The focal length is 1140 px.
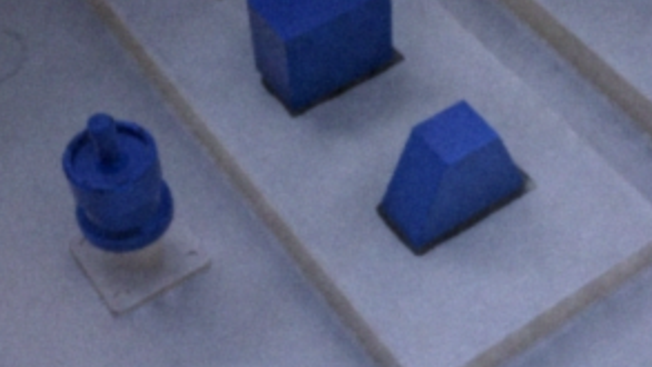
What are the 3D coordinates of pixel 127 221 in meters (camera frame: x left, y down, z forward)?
(0.029, 0.006, 0.173)

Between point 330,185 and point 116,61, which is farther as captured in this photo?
point 116,61

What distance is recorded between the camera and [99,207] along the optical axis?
0.168 meters

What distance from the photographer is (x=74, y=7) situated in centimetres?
22.7

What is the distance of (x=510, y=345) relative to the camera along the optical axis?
0.558 ft

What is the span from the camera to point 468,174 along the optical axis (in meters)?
0.171

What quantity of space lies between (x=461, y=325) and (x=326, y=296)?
24mm

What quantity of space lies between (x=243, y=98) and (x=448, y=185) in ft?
0.150

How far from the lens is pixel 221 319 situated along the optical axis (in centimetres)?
18.2

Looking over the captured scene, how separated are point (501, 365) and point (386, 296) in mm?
21

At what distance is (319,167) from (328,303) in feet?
0.074

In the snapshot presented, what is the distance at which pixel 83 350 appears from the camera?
0.180 metres

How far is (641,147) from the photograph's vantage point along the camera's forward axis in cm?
19.9

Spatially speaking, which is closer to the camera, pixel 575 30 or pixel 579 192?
pixel 579 192

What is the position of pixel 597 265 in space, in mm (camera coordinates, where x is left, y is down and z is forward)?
(-42, 13, 174)

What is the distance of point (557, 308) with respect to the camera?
0.171 meters

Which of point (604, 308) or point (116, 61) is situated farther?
point (116, 61)
